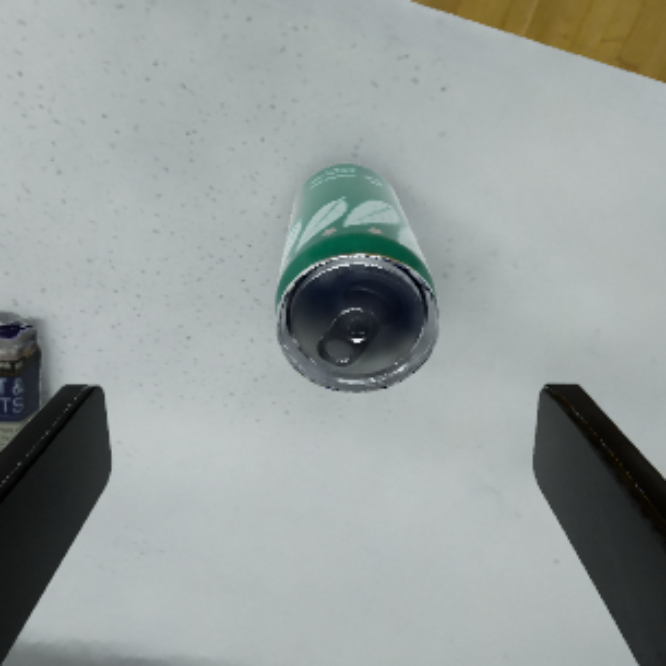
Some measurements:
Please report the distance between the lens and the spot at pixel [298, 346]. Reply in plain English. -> Somewhere near 0.161 m.
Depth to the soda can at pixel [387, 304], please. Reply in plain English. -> About 0.146 m from the camera.
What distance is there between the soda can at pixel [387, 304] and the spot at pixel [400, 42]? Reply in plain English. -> That's roughly 0.130 m.
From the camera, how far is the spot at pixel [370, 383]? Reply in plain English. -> Roughly 0.167 m.
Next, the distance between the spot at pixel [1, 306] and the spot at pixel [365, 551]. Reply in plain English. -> It comes to 0.315 m.
